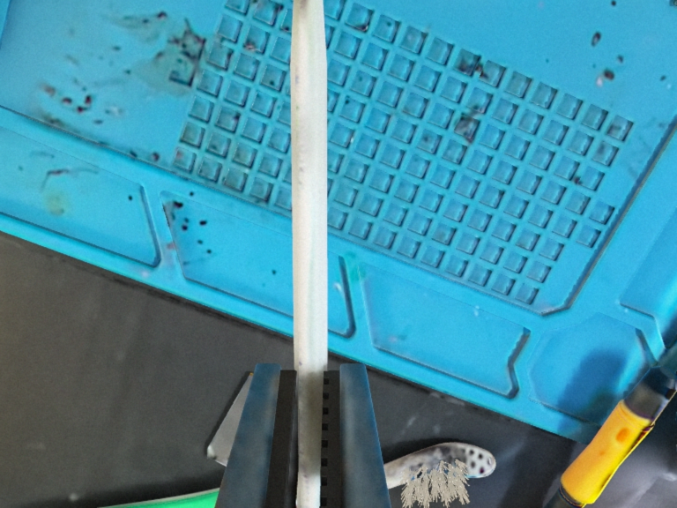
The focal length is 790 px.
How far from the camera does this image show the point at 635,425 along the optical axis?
24.6 cm

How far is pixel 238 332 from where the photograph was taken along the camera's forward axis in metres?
0.262

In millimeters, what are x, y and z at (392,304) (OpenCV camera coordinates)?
(17, 16, 252)

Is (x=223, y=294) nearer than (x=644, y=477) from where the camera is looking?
Yes

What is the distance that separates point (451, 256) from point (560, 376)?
0.056 meters

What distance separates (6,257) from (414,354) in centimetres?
13.6

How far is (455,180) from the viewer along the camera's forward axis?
0.772 feet

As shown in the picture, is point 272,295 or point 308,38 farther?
point 272,295

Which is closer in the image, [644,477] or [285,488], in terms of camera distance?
[285,488]

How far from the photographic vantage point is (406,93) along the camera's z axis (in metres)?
0.226

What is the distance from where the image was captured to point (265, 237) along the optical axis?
0.803 feet

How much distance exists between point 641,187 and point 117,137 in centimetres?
15.6

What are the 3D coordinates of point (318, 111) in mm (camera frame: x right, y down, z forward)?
(-3, -24, 131)

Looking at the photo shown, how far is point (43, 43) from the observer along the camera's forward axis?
225 mm

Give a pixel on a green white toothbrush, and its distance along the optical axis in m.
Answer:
(466, 461), 0.271 m

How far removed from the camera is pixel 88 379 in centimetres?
27.1

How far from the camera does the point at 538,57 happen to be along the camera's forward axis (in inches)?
8.68

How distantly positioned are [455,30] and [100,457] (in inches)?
7.52
